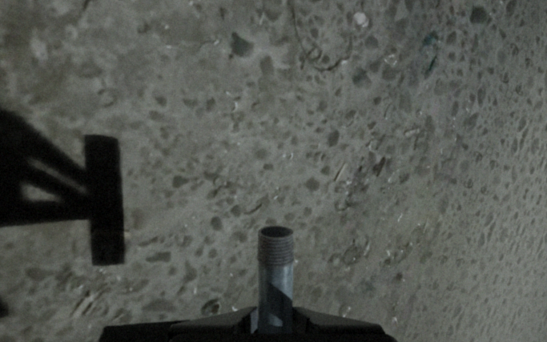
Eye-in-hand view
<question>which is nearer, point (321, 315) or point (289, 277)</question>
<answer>Point (321, 315).</answer>
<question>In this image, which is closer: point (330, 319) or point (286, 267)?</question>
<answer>Point (330, 319).</answer>
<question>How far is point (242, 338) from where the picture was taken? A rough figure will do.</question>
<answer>~8 centimetres.</answer>
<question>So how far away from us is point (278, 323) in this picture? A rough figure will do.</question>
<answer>~14 centimetres.</answer>
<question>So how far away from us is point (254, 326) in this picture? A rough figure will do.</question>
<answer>~13 centimetres.</answer>
